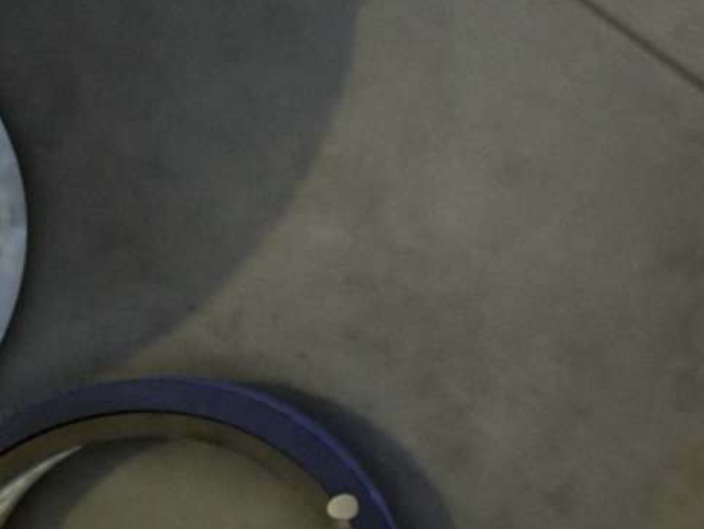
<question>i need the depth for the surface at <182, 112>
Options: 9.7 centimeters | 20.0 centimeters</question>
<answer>20.0 centimeters</answer>
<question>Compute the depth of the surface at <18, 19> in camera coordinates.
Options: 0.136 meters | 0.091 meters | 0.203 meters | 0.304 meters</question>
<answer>0.203 meters</answer>
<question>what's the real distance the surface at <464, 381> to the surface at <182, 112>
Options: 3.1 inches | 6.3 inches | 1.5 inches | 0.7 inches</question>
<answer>3.1 inches</answer>
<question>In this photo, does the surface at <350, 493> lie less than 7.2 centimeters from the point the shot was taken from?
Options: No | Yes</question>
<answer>No</answer>
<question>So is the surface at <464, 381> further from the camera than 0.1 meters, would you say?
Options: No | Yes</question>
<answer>Yes</answer>
